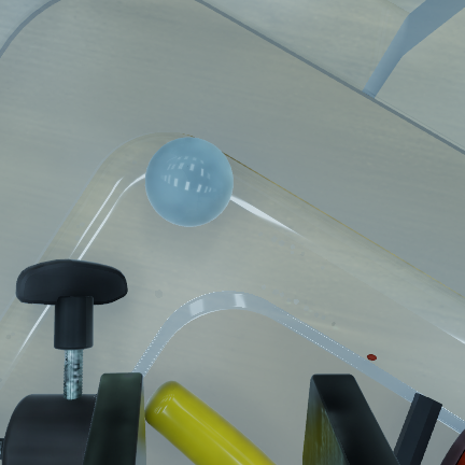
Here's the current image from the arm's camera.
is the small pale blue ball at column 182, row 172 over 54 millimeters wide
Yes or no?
No
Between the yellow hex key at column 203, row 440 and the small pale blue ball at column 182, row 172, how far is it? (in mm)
Close to 71 millimeters.
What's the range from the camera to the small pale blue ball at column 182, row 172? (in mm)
It's 129 millimeters away.
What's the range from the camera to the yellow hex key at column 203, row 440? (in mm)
Maybe 138 millimeters.
